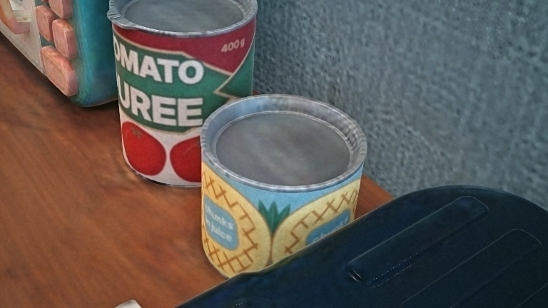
please estimate depth for pixel (x=437, y=113)
Use cm.
Answer:
about 30.9 centimeters
Is pixel (x=182, y=68) less than 13 centimeters from the camera? Write 1 for yes and 0 for no.
Answer:
0
For the log: distance between pixel (x=207, y=173) and pixel (x=437, y=113)? Use cm.
Answer:
about 11.3 centimeters
So how far away from us is pixel (x=173, y=12) in this picture? Use cm.
Answer:
about 31.1 centimeters
Depth reading at pixel (x=207, y=173)? Use cm.
Answer:
about 26.3 centimeters
how far is it pixel (x=233, y=167) to pixel (x=173, y=12)
Use cm.
Answer:
about 9.1 centimeters
Please tell me the depth of pixel (x=233, y=167) as seen from the camera. Use cm.
Answer:
about 26.3 centimeters
How far from the camera would you say pixel (x=374, y=30) is? Use cm.
Answer:
about 32.4 centimeters
